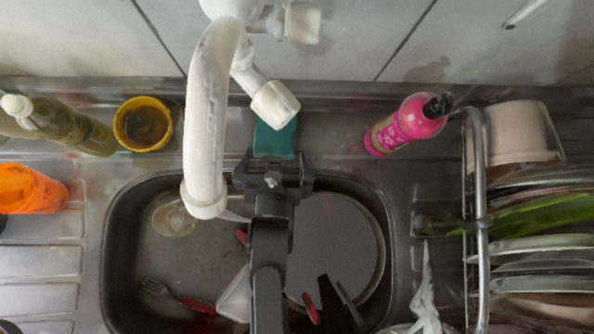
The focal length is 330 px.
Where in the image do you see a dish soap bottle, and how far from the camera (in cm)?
(60, 118), 46.1 cm

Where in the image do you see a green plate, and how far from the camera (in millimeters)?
(548, 214), 556 millimeters

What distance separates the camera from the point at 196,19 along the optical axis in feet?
1.388

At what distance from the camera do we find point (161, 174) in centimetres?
65.1

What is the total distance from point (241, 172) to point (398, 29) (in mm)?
331

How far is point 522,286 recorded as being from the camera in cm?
46.5

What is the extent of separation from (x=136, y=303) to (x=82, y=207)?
0.241 m

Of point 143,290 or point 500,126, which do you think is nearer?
point 500,126

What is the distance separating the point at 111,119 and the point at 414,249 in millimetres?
646

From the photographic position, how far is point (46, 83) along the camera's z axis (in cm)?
59.4

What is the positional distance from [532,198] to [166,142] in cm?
65.5

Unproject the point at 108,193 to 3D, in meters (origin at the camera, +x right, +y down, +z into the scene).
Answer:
(-0.365, 0.051, 0.638)

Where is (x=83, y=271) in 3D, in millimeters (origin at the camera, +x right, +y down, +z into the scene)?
(-399, 195, 615)

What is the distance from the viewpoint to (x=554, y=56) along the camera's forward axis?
523 mm

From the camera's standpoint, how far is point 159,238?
77.0cm

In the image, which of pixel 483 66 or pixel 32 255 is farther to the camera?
pixel 32 255

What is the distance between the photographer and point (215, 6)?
272 mm

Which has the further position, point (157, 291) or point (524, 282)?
point (157, 291)

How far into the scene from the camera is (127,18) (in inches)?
16.53

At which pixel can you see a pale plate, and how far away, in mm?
[560,287], 433 mm

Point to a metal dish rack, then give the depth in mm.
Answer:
(482, 311), 455 mm

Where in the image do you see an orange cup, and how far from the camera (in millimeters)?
(19,196), 584 millimeters

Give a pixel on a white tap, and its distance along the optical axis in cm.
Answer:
(222,46), 16.4 cm
